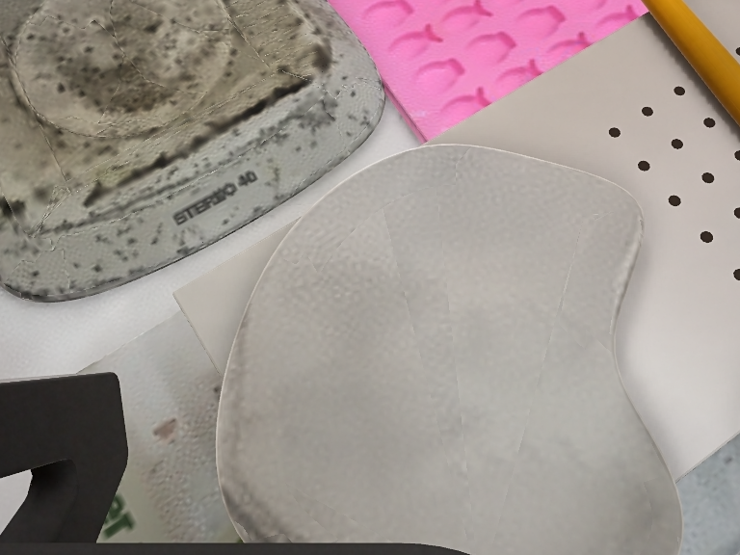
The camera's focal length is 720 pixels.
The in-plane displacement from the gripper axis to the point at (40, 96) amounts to 6.6 inches to the left and 1.3 inches up.
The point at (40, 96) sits 11.2 inches from the gripper's fingertips.
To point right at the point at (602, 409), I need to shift 1.2 inches to the right and 0.5 inches down.
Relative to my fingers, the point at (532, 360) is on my right.
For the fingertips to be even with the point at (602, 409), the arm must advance 0.9 inches.
